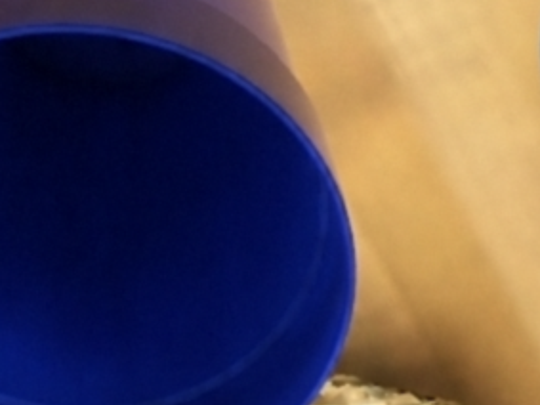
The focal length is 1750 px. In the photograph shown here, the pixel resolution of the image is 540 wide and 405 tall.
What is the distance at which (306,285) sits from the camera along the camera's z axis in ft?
1.005

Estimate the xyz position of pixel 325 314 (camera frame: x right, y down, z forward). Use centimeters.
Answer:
(0.9, 1.9, 29.5)

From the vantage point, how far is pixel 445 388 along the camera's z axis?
47.0 centimetres

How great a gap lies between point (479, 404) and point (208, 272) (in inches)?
6.02

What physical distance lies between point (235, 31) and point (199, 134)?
112 millimetres

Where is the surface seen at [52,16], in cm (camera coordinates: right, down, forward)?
(-3.2, -2.7, 26.0)

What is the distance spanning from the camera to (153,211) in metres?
0.371

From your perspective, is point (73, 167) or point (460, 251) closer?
point (73, 167)

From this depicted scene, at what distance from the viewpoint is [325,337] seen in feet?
0.956

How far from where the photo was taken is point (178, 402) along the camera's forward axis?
1.039 ft

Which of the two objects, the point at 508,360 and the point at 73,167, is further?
the point at 508,360

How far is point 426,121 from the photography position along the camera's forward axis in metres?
0.432

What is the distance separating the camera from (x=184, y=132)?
0.394 meters

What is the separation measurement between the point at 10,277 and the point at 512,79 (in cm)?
14.5

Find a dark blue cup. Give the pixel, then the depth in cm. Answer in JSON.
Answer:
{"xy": [105, 104], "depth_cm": 41.4}

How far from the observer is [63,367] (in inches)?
12.85

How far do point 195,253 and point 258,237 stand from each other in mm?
20
